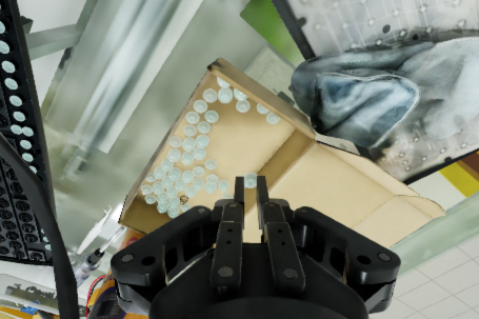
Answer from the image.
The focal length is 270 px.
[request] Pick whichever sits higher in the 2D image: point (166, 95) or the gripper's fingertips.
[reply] point (166, 95)
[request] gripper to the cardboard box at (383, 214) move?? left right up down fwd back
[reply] 0.138 meters right / 0.057 meters down / 0.051 meters forward
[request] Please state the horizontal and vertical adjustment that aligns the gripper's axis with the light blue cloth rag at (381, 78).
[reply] 0.107 meters right / 0.078 meters up
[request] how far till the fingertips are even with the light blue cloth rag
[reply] 0.043 meters
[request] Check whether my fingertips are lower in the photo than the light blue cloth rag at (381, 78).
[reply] yes
